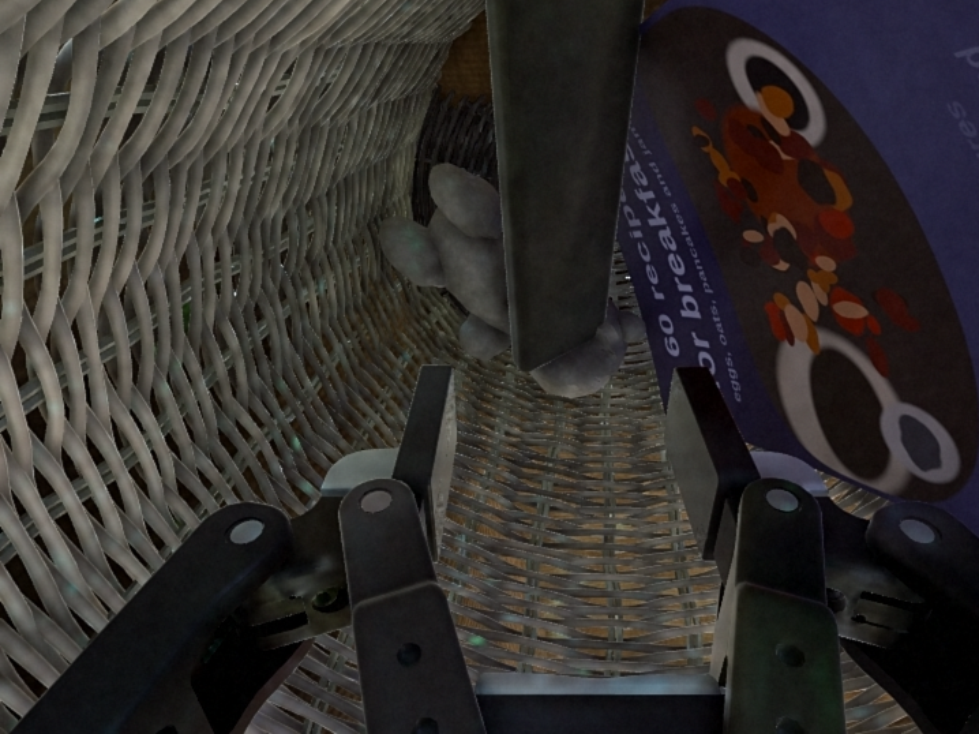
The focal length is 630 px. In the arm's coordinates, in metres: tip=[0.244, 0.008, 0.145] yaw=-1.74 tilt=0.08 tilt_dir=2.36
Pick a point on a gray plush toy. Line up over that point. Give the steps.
Gray plush toy: at (465, 212)
Spot straight below the gripper: (561, 240)
Error right in the image ≈ -0.036 m
Error up in the image ≈ -0.001 m
Image right, in the arm's axes = (cos(yaw), sin(yaw)) = (cos(-1.74), sin(-1.74)) = (-0.168, -0.986)
Image up, in the arm's axes = (-sin(yaw), cos(yaw)) = (0.986, -0.168)
Move = error right × image right + error up × image up = -0.036 × (-0.168, -0.986) + (-0.001) × (0.986, -0.168) = (0.005, 0.036) m
Target = tip + move = (0.244, 0.008) + (0.005, 0.036) = (0.249, 0.044) m
Length of the move = √(0.005² + 0.036²) = 0.036 m
Already lined up (within 0.02 m)? 0.036 ≥ 0.02, so no
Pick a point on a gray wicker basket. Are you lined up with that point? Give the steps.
Gray wicker basket: at (321, 51)
Spot straight below the gripper: (561, 240)
Error right in the image ≈ -0.062 m
Error up in the image ≈ 0.065 m
Image right, in the arm's axes = (cos(yaw), sin(yaw)) = (cos(-1.74), sin(-1.74)) = (-0.168, -0.986)
Image up, in the arm's axes = (-sin(yaw), cos(yaw)) = (0.986, -0.168)
Move = error right × image right + error up × image up = -0.062 × (-0.168, -0.986) + 0.065 × (0.986, -0.168) = (0.075, 0.050) m
Target = tip + move = (0.244, 0.008) + (0.075, 0.050) = (0.319, 0.058) m
Length of the move = √(0.075² + 0.050²) = 0.090 m
Lined up (within 0.02 m)? 0.090 ≥ 0.02, so no
